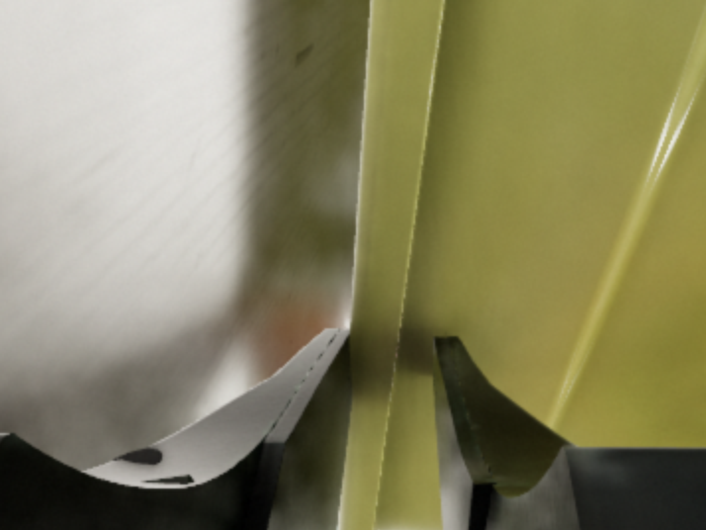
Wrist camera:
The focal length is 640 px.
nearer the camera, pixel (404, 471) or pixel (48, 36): pixel (48, 36)
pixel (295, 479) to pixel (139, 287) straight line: 0.035 m
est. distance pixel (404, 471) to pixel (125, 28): 0.142 m
